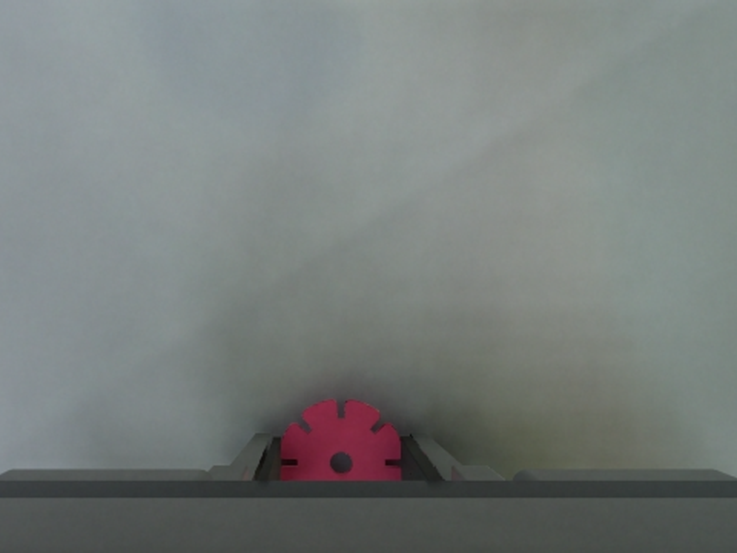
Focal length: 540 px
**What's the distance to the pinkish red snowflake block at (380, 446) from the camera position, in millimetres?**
141 millimeters.

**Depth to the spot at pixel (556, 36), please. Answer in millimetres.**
157 millimeters.

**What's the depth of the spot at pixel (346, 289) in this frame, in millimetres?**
148 millimeters.

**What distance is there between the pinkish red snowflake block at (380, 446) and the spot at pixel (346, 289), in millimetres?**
42 millimeters.

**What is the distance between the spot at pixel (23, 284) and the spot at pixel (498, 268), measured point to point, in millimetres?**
129 millimeters.

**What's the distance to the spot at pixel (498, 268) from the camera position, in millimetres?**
151 millimeters.

